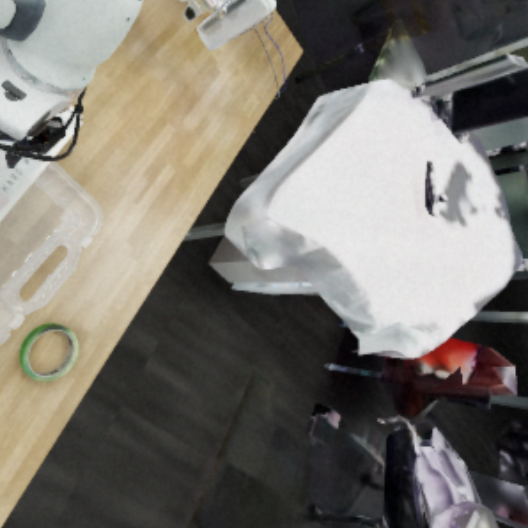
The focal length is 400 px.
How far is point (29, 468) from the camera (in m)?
0.716
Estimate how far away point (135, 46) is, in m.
0.989
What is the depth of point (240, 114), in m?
1.194
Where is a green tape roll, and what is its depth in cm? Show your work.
Location: (73, 357)
Edges: (29, 333), (67, 371)
Span in the image = √((67 - 29)² + (371 - 333)²) = 54 px
True span ≈ 10.1 cm
Depth = focal length · true span / span in the image = 400 · 10.1 / 54 = 74.8 cm
